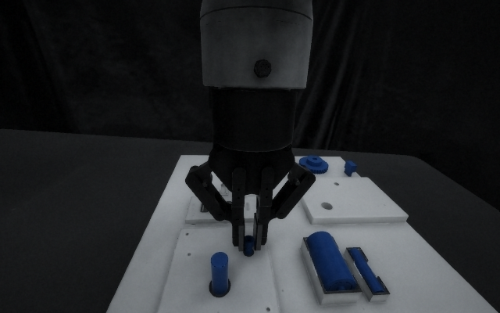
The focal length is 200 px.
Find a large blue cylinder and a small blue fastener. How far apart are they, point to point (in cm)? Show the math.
Large blue cylinder: pixel (332, 257), depth ≈ 21.3 cm
Small blue fastener: pixel (250, 243), depth ≈ 23.0 cm
Gap across the image ≈ 8.7 cm
Depth gap = 23.0 − 21.3 = 1.7 cm
Distance = √(gap across the image² + depth gap²) = √(8.7² + 1.7²) = 8.9 cm
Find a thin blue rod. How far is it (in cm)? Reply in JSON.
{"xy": [358, 258], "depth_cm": 23.5}
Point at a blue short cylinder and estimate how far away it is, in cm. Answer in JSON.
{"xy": [223, 263], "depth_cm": 18.3}
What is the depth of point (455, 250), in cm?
27.8
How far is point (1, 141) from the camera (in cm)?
49.2
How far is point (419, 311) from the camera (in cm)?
20.2
